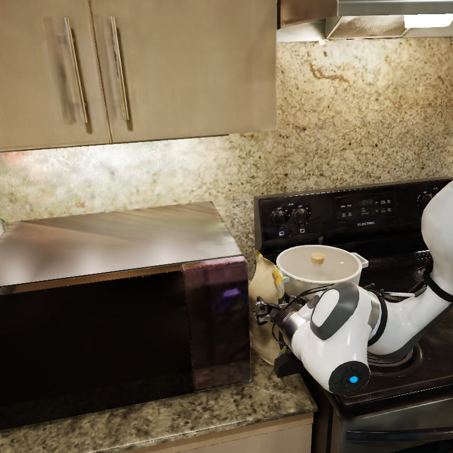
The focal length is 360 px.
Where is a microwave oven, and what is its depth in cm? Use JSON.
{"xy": [114, 271], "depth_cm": 76.0}
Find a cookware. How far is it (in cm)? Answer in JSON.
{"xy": [318, 261], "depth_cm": 107.5}
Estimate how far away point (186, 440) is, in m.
0.83
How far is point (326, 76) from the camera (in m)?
1.18
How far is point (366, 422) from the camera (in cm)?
77.5
